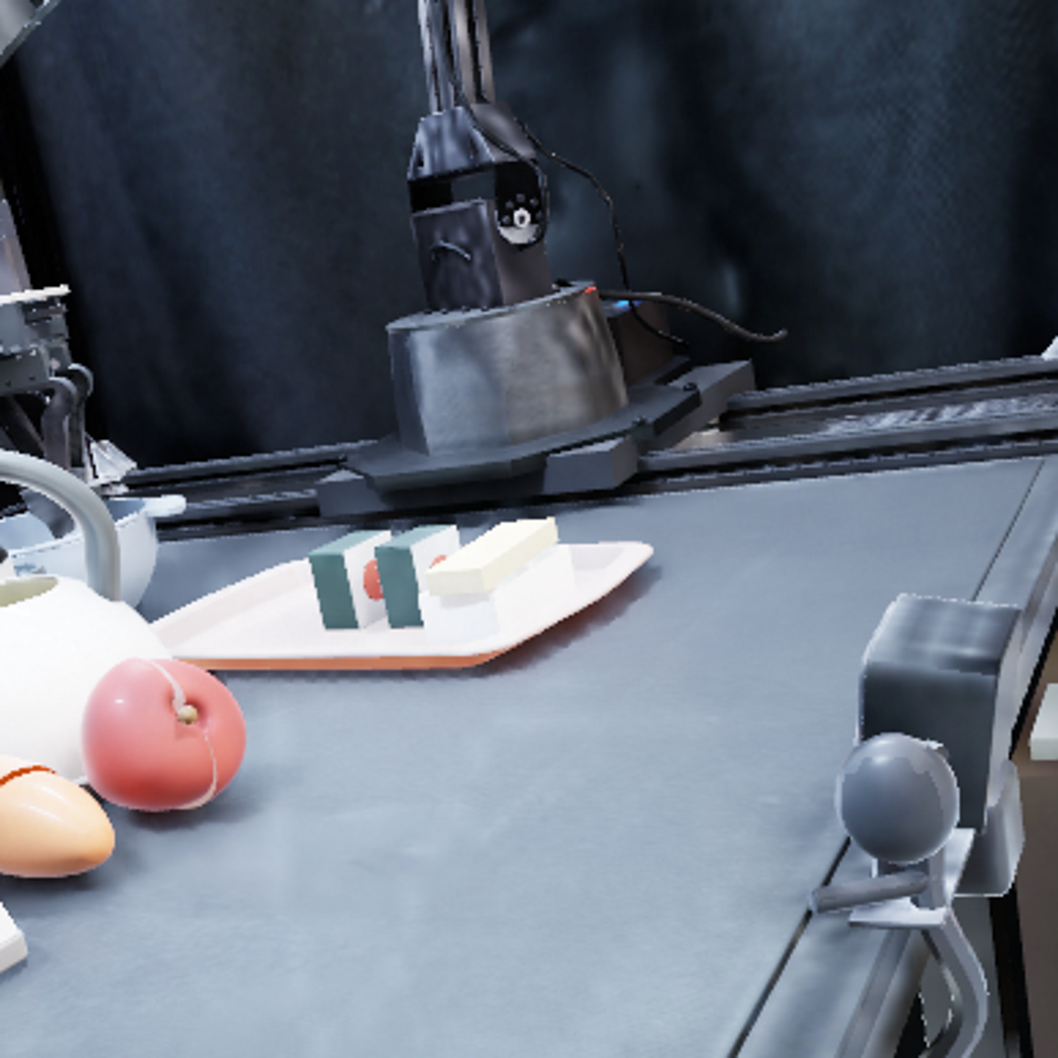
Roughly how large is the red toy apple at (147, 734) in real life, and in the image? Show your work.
Real size ≈ 5.3 cm
Edge pixels: (79, 734), (246, 734)
Size in the image = 246 - 79 = 167 px
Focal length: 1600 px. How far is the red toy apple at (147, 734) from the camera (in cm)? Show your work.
Depth = focal length · real size / size in the image = 1600 · 5.3 / 167 = 50.8 cm
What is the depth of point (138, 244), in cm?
120.1
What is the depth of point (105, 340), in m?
1.245
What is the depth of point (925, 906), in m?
0.361
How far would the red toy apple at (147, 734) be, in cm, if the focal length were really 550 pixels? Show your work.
Depth = focal length · real size / size in the image = 550 · 5.3 / 167 = 17.5 cm
